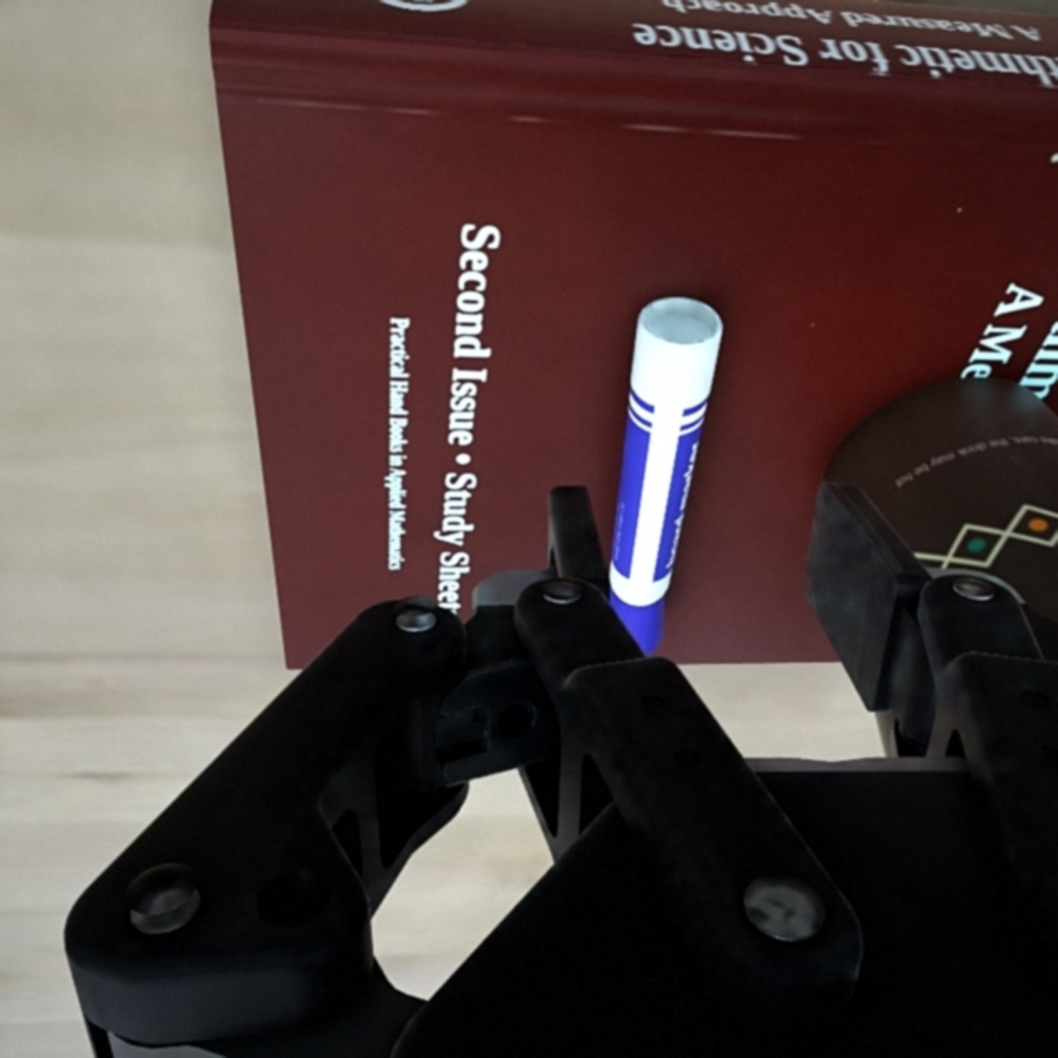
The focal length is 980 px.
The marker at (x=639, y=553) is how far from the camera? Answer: 261 millimeters
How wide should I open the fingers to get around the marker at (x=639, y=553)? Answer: 17 millimeters
